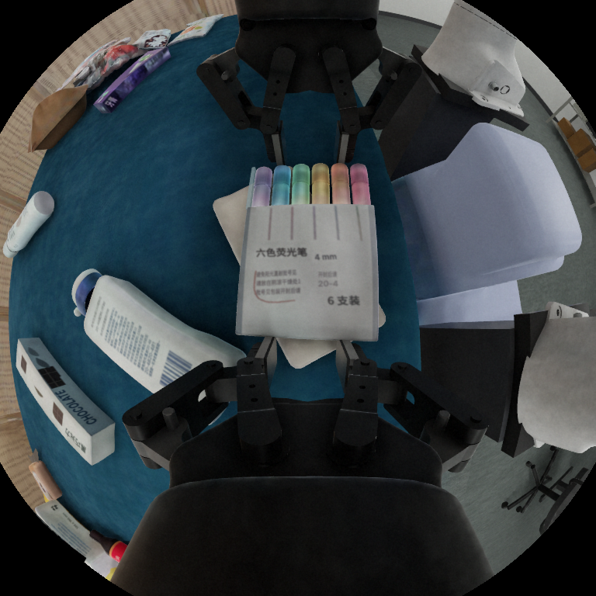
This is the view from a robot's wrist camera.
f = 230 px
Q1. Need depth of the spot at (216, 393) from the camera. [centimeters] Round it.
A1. 10 cm.

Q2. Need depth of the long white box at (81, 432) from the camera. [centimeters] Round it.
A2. 14 cm.

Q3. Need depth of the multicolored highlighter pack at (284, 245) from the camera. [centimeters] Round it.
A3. 16 cm.

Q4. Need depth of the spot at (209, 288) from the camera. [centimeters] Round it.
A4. 20 cm.

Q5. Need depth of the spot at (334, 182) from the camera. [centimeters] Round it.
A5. 16 cm.

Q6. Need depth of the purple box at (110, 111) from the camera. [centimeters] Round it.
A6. 24 cm.

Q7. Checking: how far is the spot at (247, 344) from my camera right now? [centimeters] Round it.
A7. 19 cm.

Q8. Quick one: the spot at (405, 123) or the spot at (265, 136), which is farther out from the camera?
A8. The spot at (405, 123).

